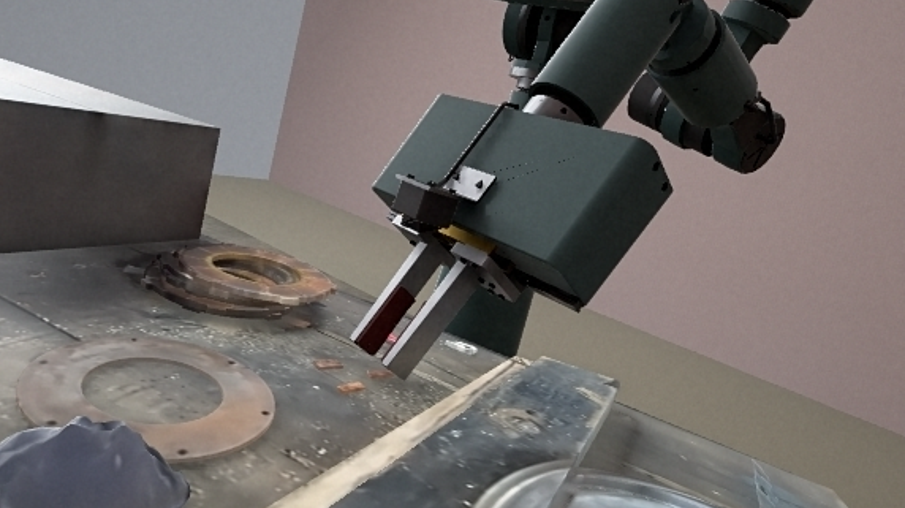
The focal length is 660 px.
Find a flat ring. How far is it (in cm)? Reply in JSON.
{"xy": [203, 437], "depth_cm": 25.7}
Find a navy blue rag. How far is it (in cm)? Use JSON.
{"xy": [32, 500], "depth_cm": 18.4}
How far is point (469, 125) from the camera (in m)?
0.38
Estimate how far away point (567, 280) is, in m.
0.30
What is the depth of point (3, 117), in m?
0.38
